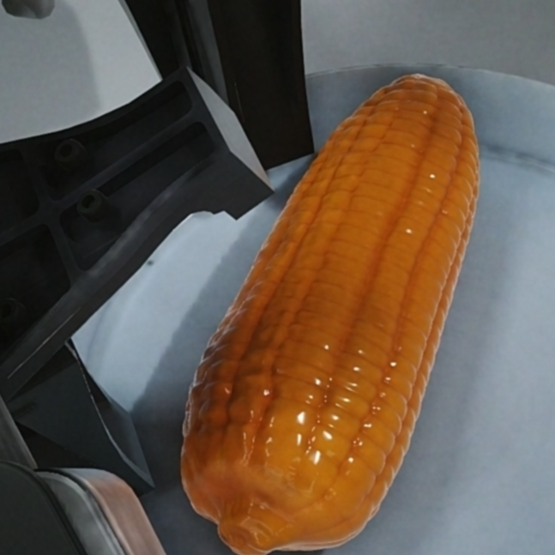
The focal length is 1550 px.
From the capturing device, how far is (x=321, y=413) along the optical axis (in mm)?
309

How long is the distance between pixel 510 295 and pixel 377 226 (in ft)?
0.17

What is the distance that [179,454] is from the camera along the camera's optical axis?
352mm

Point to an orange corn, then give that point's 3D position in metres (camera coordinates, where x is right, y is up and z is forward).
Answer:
(318, 338), at (0.008, -0.012, 0.317)

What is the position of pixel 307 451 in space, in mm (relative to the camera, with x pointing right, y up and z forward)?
(6, -34, 305)

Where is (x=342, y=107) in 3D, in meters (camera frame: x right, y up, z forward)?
(0.017, 0.044, 0.399)

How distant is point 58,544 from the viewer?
19.1 centimetres

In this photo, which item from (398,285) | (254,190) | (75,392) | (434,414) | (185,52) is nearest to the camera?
(254,190)

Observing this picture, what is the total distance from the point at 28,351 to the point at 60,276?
0.01 m

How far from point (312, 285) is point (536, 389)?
6.8cm

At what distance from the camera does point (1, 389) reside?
0.25 m

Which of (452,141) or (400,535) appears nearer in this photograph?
(400,535)

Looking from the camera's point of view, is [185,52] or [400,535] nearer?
[400,535]

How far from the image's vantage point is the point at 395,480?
0.35 meters

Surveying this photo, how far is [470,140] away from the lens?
0.37 metres

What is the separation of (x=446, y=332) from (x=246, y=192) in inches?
4.70

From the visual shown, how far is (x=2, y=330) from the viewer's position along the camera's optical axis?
0.26 metres

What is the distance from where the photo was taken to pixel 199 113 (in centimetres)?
25.8
